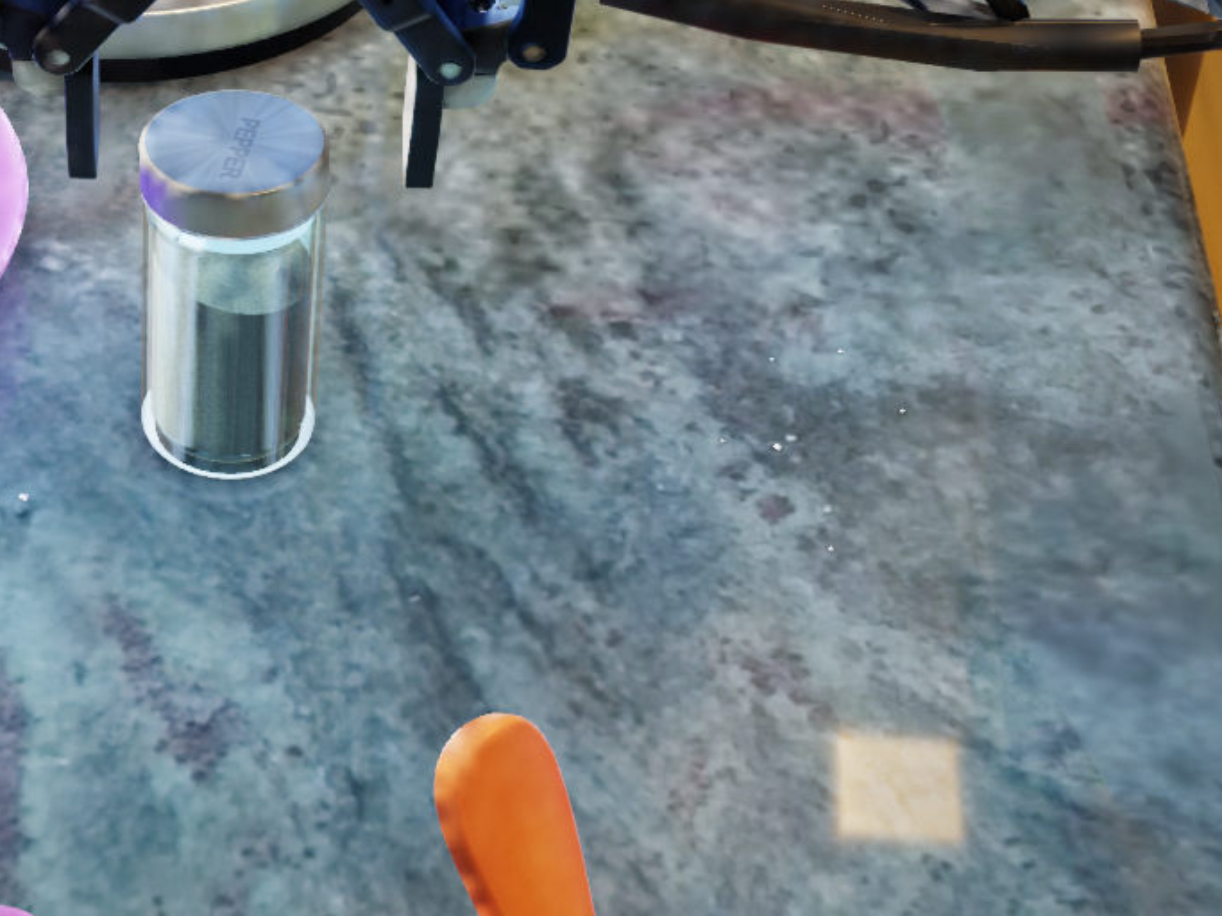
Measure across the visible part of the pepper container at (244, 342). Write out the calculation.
Physical size ≈ 4.3 cm
Edge pixels: (141, 338), (320, 341)
Size in pixels = √((320 − 141)² + (341 − 338)²) = 179 px
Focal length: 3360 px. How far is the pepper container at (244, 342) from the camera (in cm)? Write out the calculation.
Depth = focal length × physical size ÷ size in pixels = 3360 × 4.3 ÷ 179 = 80.7 cm
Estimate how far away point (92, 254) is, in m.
0.901
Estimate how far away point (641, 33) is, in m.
0.998
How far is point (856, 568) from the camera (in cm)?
81.9
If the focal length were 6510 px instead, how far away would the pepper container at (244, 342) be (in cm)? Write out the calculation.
Depth = focal length × physical size ÷ size in pixels = 6510 × 4.3 ÷ 179 = 156.4 cm
